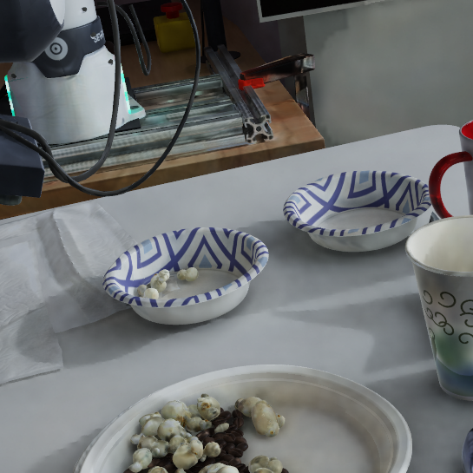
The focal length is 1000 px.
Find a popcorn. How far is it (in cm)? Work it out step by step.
Position in the image: (184, 455)
Endpoints: (172, 462), (216, 442)
Apparent size = sqrt((216 - 172)**2 + (462 - 442)**2) = 48 px
Real size ~ 3.2 cm
Depth = focal length * real size / apparent size = 1000 * 3.2 / 48 = 66.7 cm
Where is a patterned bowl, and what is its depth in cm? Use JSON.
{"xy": [205, 246], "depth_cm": 95.6}
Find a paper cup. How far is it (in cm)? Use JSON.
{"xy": [462, 315], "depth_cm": 68.2}
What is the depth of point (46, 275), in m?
0.99
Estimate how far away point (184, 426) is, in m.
0.72
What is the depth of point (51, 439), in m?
0.73
